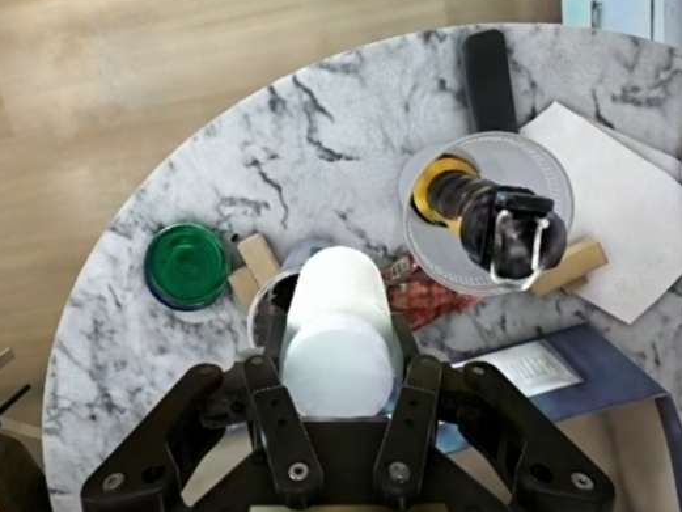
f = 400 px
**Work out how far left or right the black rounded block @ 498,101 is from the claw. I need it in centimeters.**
Right 15.3 centimeters

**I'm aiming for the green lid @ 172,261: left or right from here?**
Left

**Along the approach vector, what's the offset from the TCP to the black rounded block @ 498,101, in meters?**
0.199 meters

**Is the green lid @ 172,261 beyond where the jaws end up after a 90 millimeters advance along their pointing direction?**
Yes

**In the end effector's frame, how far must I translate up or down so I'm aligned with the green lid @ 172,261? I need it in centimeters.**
Down 4.1 centimeters

